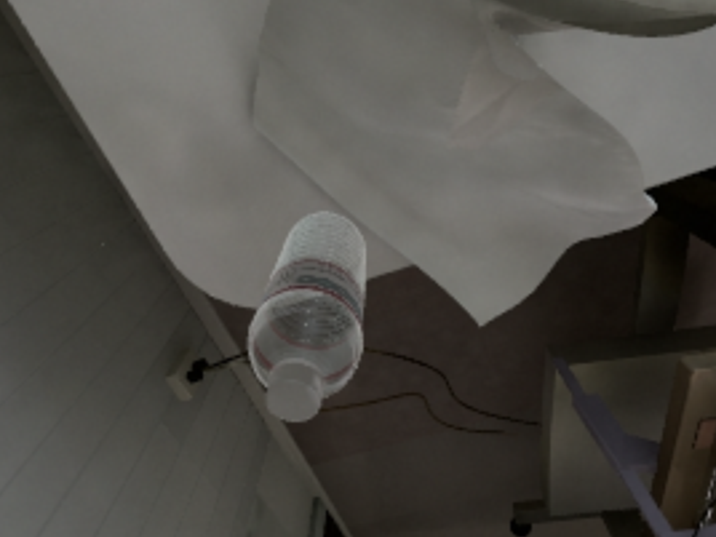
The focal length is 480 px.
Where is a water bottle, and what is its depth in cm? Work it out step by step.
Position in the image: (305, 284)
Opposite edges: (262, 301), (363, 306)
Span in pixels = √((363 - 262)² + (306 - 301)²) = 101 px
True span ≈ 5.8 cm
Depth = focal length × true span / span in pixels = 480 × 5.8 / 101 = 27.6 cm
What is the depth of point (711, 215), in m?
0.757
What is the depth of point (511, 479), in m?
1.608
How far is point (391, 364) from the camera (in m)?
1.369
